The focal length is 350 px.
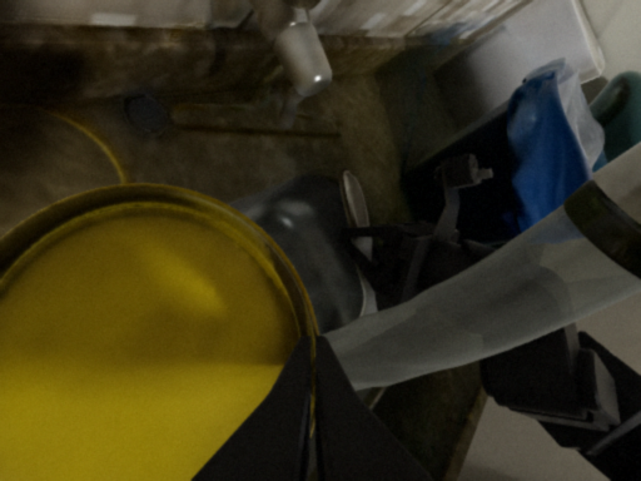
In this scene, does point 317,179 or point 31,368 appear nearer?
point 31,368

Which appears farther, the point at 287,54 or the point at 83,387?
the point at 287,54

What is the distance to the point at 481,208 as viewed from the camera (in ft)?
1.574

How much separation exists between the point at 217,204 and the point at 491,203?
0.441m

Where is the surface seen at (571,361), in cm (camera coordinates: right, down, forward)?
(17.7, 8.5, 24.8)

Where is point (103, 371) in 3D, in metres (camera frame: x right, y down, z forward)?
(-0.068, 0.041, 0.111)

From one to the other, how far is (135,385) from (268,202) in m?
0.399

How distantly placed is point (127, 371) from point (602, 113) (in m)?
0.787

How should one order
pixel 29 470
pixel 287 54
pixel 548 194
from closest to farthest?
1. pixel 29 470
2. pixel 287 54
3. pixel 548 194

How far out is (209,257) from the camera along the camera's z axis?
118 mm

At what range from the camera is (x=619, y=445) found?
405 mm

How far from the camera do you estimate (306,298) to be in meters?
0.110

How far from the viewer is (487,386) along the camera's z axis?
0.290 metres

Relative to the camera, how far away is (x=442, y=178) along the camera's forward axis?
304 millimetres

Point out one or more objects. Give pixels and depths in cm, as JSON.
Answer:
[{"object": "dark grey bottle cap", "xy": [143, 114], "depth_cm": 28.3}]

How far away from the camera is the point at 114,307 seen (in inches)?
4.49

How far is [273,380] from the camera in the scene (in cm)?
11.2

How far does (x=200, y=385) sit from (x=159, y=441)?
20mm
